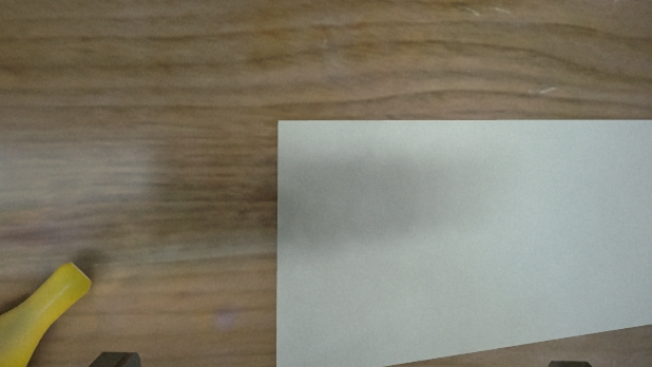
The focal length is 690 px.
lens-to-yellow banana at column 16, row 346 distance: 209mm
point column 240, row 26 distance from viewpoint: 247mm
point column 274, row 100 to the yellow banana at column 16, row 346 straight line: 119mm
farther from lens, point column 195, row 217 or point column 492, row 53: point column 492, row 53
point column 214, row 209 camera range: 252mm
